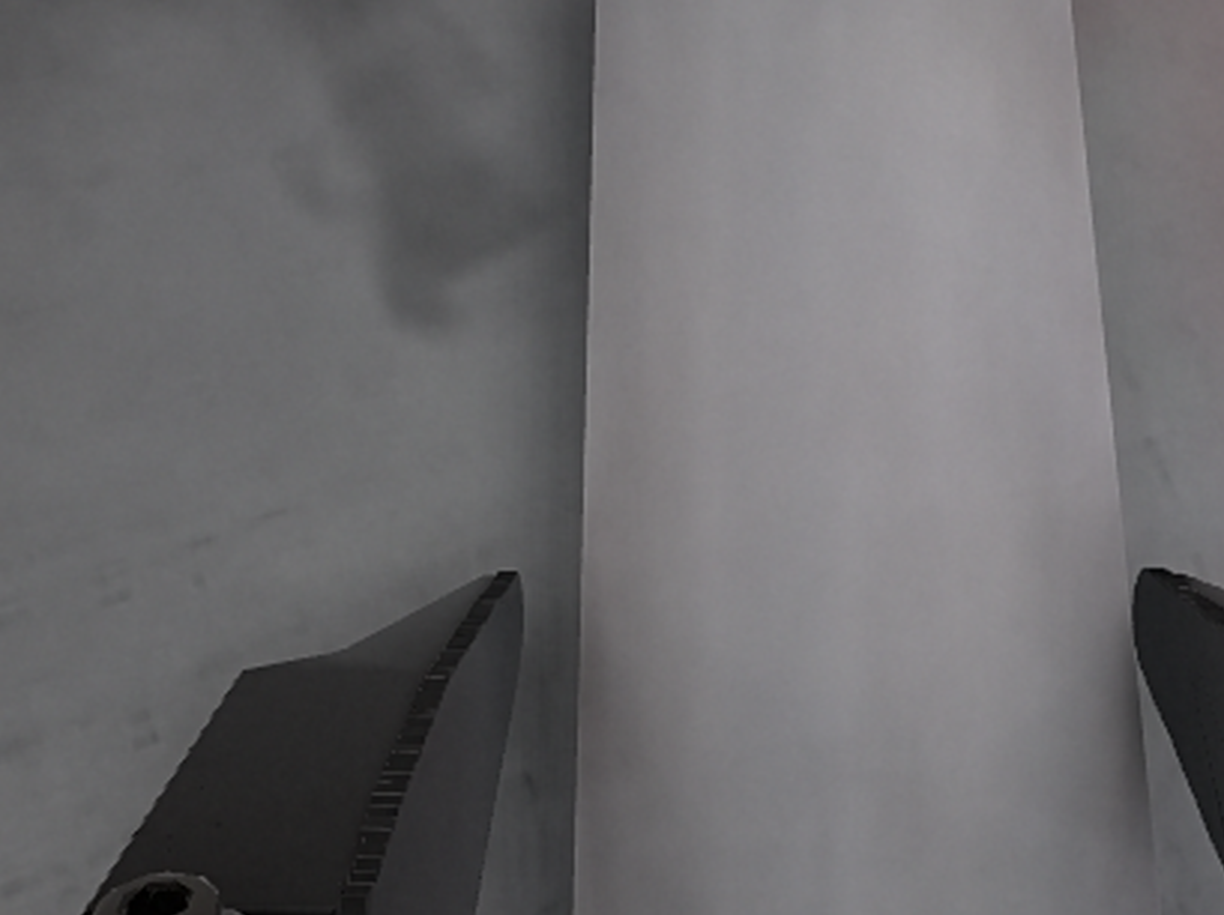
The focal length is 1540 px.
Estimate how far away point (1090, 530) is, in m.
0.112
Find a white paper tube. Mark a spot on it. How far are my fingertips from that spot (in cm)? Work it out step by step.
Where the fingertips would meet: at (825, 599), depth ~ 13.2 cm
White paper tube: at (770, 814), depth ~ 10.0 cm
Forward = object depth - fingertip depth = 10.0 - 13.2 = -3.2 cm
Right of the fingertips ~ -0.7 cm
Down from the fingertips ~ 1.1 cm
Distance = sqrt(forward**2 + right**2 + down**2) = sqrt((-3.2)**2 + (-0.7)**2 + 1.1**2) = 3.5 cm
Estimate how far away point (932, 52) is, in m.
0.119
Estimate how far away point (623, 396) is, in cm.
12.0
